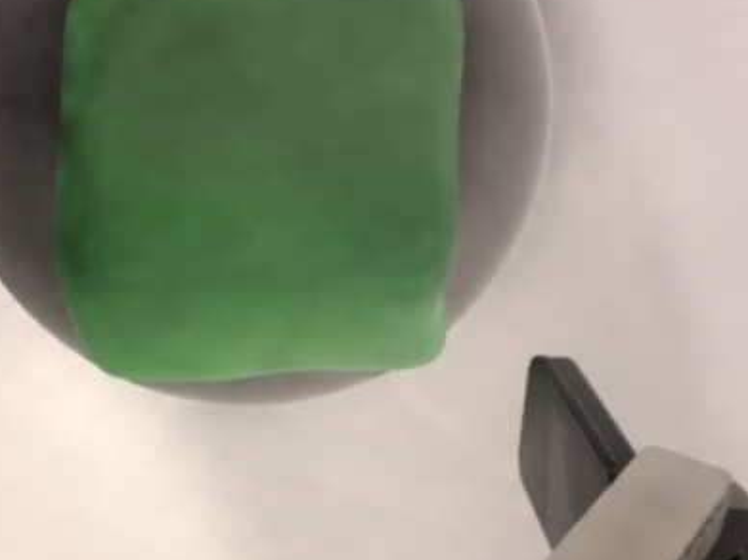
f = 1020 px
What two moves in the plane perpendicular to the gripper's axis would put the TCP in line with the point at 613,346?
right: 0.112 meters, down: 0.063 meters
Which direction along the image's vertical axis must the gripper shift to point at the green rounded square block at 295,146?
up
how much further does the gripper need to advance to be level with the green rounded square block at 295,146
roughly 0.028 meters
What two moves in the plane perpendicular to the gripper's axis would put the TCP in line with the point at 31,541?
left: 0.079 meters, down: 0.142 meters
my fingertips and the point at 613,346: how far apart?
roughly 0.187 meters
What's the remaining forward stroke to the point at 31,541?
roughly 0.141 meters
